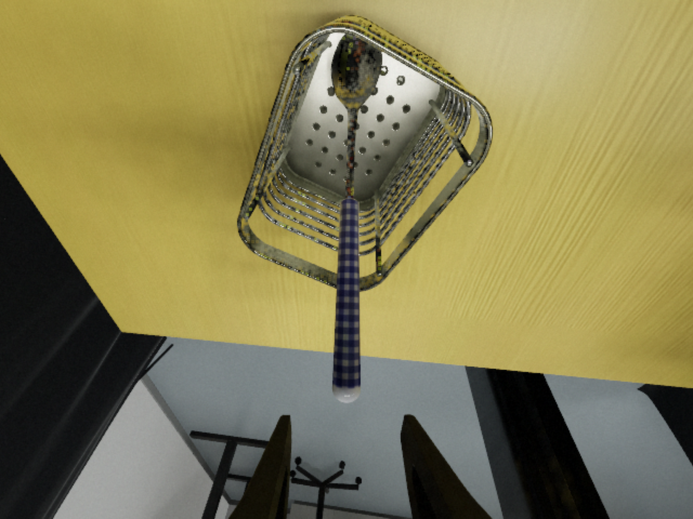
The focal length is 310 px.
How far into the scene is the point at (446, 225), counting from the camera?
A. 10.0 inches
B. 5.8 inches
A
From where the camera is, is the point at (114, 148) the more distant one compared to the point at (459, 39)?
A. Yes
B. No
A
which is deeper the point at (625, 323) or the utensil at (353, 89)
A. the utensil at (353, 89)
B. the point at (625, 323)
B
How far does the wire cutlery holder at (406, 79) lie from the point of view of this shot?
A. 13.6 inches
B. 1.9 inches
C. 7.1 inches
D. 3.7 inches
C
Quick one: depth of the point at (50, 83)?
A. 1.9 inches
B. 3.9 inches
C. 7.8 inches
C
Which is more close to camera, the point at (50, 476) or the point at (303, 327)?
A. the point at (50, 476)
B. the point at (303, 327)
B
